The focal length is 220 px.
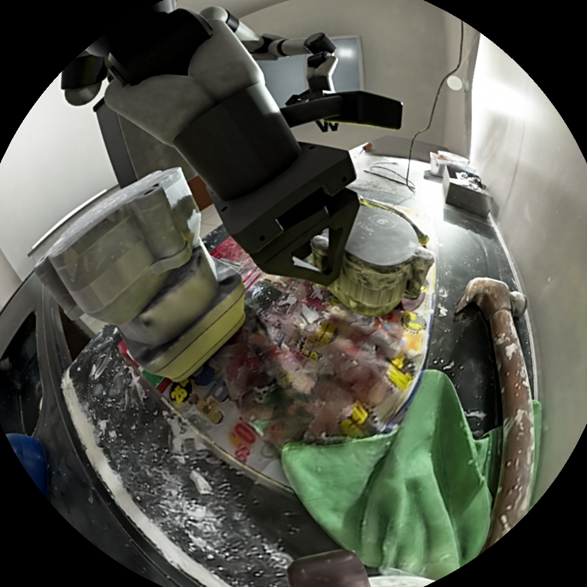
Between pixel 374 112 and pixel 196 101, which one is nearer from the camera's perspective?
pixel 196 101

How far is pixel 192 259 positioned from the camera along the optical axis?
147mm

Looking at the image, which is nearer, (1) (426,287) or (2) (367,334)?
(2) (367,334)

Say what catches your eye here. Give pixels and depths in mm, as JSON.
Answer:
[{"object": "rectangular tray", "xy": [469, 200], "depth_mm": 323}, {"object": "grey chunky cylinder", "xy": [128, 226], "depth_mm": 90}]

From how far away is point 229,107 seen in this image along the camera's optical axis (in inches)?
2.57

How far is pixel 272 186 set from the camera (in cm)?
9.3

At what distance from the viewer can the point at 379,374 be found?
0.479ft

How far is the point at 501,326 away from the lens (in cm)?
13.8

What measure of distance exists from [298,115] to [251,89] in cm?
3.8

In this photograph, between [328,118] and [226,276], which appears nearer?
[328,118]

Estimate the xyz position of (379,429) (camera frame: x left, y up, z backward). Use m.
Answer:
(-0.058, -0.092, -0.123)

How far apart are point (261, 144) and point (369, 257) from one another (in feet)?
0.351

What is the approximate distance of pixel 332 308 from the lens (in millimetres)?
203

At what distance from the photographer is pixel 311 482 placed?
0.095 meters

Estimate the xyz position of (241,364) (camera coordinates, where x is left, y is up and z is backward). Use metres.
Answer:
(0.042, -0.058, -0.171)

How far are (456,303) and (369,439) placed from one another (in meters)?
0.164

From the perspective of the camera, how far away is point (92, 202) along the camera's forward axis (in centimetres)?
111.7

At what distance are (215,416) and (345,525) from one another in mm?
119
